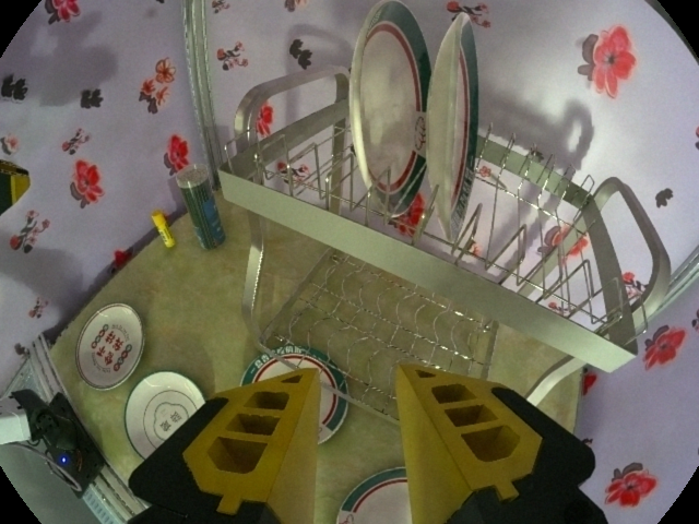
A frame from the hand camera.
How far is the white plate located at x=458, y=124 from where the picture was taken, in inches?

10.0

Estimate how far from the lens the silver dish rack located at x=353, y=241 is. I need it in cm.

17.9

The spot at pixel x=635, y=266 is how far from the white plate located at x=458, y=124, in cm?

48.2

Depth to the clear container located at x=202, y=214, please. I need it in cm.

52.7

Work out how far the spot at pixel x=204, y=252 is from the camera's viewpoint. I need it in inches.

23.6

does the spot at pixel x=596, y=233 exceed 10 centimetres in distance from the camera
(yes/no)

Yes.

